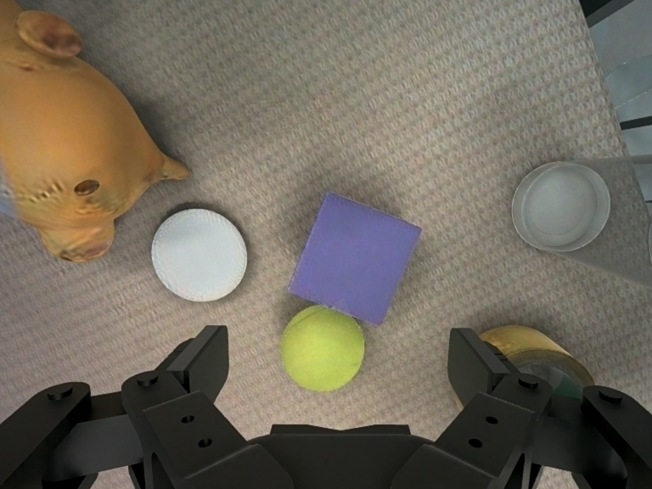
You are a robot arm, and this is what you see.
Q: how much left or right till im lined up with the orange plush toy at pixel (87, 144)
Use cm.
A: Left 14.7 centimetres.
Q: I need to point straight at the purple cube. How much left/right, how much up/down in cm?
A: Right 0.8 centimetres, up 2.1 centimetres.
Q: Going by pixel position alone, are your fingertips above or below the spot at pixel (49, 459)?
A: Above.
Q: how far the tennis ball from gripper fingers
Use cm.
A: 12.6 centimetres.
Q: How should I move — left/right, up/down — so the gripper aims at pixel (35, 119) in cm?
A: Left 16.7 centimetres, up 9.8 centimetres.
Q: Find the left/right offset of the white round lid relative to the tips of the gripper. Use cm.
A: Left 11.4 centimetres.
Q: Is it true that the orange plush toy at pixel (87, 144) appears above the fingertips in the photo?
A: Yes.
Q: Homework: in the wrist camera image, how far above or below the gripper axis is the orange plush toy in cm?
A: Up 8.5 centimetres.
